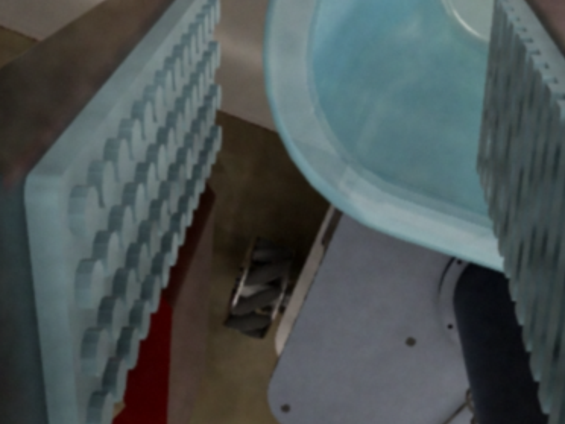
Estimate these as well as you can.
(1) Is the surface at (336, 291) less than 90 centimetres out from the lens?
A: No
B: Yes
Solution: A
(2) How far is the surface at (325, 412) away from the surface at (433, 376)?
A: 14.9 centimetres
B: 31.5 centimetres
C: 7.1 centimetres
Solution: A
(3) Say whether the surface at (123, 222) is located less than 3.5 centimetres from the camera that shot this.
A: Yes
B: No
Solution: B
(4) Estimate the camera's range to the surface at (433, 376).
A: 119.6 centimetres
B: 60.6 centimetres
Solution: A
